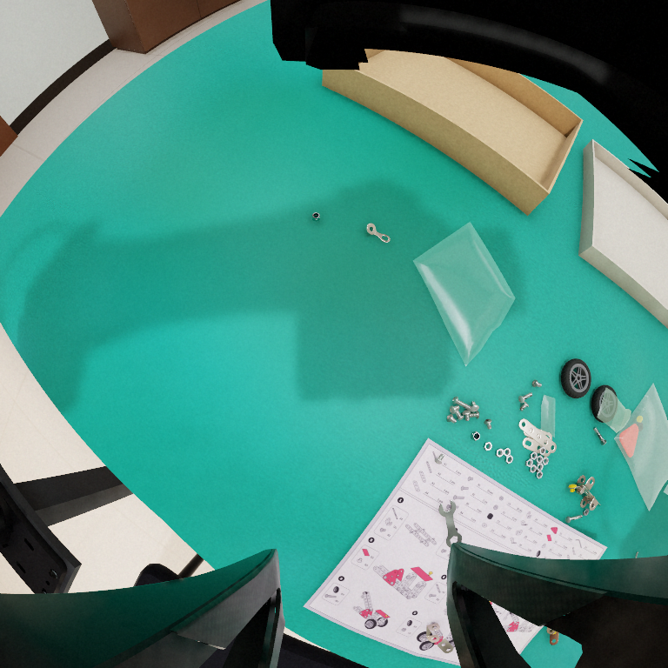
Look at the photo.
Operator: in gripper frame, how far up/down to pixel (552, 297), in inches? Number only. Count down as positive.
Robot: -4.4
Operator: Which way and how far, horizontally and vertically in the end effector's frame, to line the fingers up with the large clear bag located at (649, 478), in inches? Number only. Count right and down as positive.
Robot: 13.2, 3.2
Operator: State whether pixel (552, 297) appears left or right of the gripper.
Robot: right
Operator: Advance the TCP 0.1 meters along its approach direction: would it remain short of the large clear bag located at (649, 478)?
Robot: Yes.
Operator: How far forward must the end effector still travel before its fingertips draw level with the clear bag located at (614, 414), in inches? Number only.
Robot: 6.4
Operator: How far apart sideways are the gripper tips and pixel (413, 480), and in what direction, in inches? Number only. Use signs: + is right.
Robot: 2.0
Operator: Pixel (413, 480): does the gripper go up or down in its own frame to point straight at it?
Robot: down
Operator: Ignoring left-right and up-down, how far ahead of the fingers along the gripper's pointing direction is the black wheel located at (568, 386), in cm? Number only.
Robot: 16.8
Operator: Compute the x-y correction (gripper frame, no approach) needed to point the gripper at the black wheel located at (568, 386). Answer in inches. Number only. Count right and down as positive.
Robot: 7.7, -1.2
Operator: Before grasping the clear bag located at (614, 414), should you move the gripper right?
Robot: Yes.
